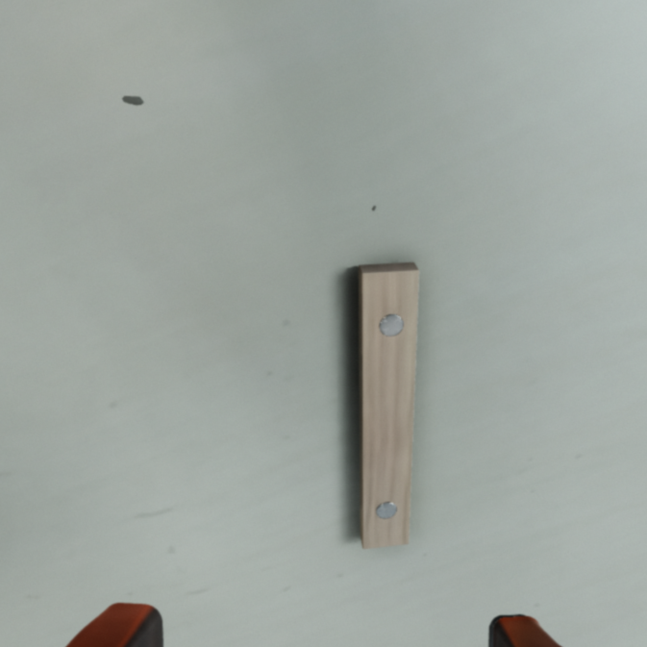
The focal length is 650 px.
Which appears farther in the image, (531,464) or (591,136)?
(531,464)

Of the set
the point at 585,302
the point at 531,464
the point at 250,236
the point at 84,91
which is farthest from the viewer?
the point at 531,464

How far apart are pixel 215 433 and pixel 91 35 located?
123mm

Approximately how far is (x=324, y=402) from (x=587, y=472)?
0.107m

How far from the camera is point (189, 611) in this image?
0.253 m

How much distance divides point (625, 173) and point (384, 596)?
181mm

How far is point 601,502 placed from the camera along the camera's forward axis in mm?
249

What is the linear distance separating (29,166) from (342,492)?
14.6cm

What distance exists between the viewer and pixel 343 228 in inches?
7.52

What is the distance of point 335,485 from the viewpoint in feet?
0.764

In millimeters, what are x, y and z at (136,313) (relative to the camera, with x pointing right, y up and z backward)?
(-56, 3, -197)

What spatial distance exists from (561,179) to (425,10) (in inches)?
2.48

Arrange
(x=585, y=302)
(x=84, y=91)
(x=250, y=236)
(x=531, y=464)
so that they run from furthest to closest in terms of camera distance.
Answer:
(x=531, y=464), (x=585, y=302), (x=250, y=236), (x=84, y=91)

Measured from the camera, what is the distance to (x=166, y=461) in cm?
22.1

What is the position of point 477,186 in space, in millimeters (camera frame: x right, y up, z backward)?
(45, 40, -189)

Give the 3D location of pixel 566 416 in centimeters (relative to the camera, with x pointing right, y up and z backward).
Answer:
(8.7, -3.3, -23.0)

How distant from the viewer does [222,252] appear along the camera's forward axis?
0.191 meters

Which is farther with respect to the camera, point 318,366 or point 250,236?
point 318,366

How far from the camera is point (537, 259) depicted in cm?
20.1

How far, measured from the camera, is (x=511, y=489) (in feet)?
0.794

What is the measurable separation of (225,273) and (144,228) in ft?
0.086

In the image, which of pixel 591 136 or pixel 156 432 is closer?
pixel 591 136

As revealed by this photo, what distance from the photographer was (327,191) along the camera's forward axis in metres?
0.186
